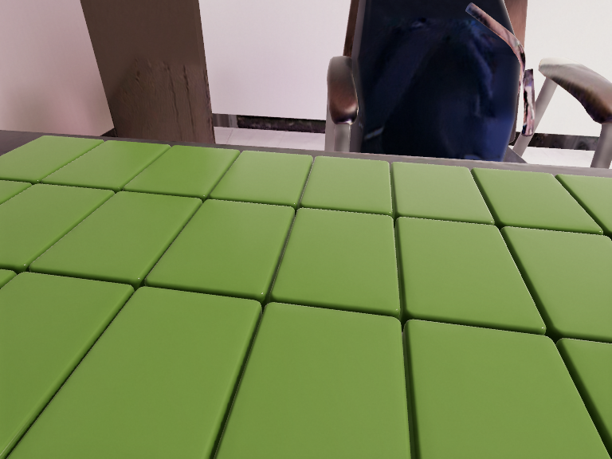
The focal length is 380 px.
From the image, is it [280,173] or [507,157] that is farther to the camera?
[507,157]

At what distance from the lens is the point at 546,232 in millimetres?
131

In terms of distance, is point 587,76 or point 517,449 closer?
point 517,449

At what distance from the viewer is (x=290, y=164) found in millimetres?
174

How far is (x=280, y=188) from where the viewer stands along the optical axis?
0.15m

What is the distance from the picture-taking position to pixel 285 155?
183 millimetres

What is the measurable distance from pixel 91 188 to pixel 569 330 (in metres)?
0.17

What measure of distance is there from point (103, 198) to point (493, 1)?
3.329 ft

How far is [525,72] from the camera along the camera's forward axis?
33.70 inches

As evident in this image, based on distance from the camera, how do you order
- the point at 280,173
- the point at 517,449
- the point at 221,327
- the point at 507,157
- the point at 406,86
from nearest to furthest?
the point at 517,449 → the point at 221,327 → the point at 280,173 → the point at 406,86 → the point at 507,157

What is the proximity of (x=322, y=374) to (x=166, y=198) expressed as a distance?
97 mm

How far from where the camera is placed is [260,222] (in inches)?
5.23

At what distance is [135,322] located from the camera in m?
0.09

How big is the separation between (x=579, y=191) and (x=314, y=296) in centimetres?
12.8

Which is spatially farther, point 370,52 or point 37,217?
point 370,52

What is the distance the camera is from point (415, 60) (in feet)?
2.67

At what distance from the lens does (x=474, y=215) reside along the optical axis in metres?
0.14

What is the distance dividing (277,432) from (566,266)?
99 millimetres

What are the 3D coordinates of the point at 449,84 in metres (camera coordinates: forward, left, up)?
(0.795, -0.301, 0.306)

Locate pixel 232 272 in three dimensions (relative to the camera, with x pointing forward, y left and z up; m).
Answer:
(0.110, 0.022, -0.012)

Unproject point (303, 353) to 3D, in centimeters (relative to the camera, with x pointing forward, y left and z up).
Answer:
(8.7, 0.1, -2.9)

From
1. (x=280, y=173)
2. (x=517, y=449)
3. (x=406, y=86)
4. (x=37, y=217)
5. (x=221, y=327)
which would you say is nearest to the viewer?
(x=517, y=449)

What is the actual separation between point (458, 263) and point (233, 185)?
0.09m
